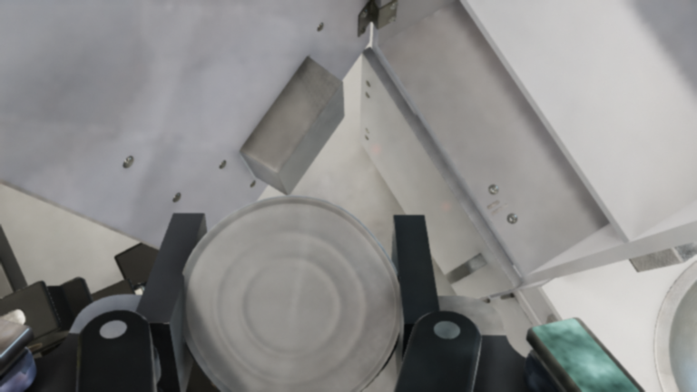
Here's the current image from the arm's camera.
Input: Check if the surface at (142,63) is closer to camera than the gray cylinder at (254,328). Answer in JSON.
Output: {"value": false}
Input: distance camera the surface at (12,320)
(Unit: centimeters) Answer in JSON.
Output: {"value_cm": 22.6}
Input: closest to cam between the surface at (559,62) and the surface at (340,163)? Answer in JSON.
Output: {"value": "surface at (559,62)"}
